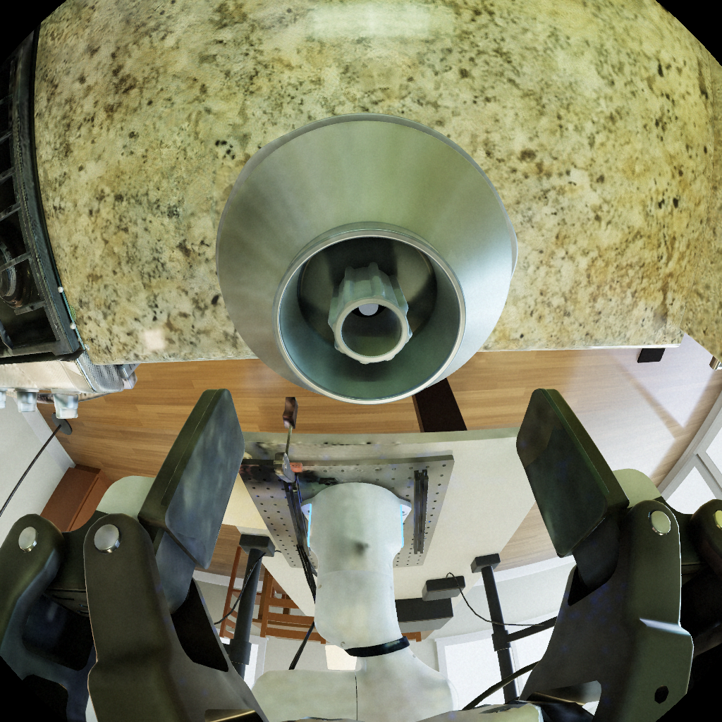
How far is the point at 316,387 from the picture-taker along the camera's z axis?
0.326 ft

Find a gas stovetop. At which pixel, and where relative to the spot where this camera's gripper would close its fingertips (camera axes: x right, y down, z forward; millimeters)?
(60, 315), offset (-342, -61, 160)

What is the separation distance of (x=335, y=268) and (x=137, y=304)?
10.24 inches

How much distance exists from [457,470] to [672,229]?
46.3 cm

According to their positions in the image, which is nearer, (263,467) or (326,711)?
(326,711)

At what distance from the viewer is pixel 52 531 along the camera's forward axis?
0.031 m

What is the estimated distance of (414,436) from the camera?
46.2 centimetres

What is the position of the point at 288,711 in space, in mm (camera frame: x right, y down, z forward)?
(-77, 374, 187)

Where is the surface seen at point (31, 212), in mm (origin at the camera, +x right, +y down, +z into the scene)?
(-341, -153, 178)

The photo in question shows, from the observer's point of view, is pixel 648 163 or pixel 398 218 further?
pixel 648 163

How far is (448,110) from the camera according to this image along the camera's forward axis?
0.178 meters

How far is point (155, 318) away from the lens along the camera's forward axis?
26.7cm

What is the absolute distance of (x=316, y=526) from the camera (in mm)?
443

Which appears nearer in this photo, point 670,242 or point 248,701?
point 248,701

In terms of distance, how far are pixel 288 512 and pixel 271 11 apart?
0.668 m

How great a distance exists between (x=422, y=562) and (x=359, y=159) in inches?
32.35

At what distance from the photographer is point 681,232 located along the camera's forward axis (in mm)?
206

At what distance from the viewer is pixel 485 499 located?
545mm
